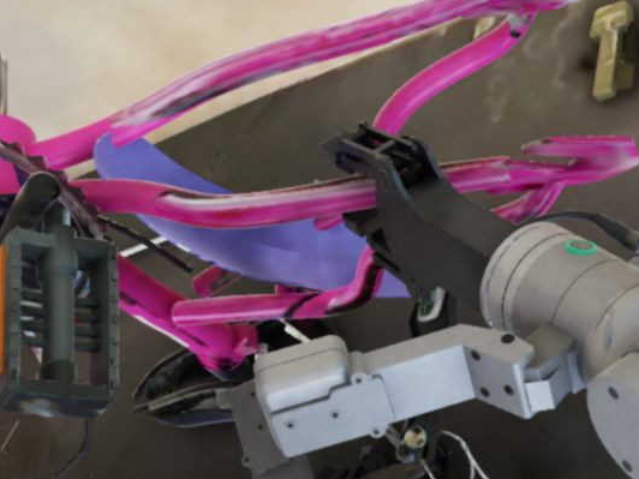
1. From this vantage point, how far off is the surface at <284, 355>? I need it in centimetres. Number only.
66.3
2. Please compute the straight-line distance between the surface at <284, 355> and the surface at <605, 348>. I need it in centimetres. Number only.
13.9
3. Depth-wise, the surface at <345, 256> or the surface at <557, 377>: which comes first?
surface at <557, 377>
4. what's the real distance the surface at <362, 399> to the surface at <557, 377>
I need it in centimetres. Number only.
8.4
